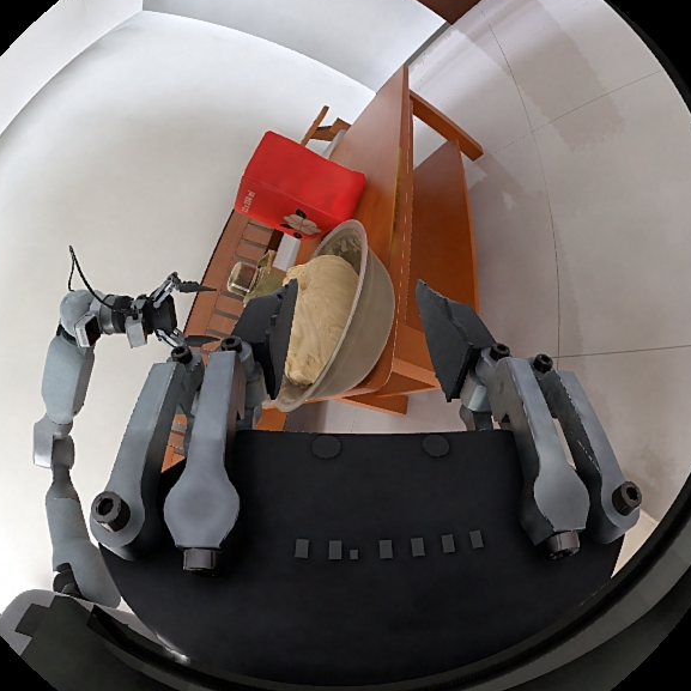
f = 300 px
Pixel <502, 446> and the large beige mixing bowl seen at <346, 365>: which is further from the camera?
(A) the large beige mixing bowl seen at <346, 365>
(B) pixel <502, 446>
(A)
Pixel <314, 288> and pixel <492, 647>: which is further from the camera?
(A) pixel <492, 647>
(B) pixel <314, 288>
(B)
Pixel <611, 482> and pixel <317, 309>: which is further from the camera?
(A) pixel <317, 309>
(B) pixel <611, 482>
(A)
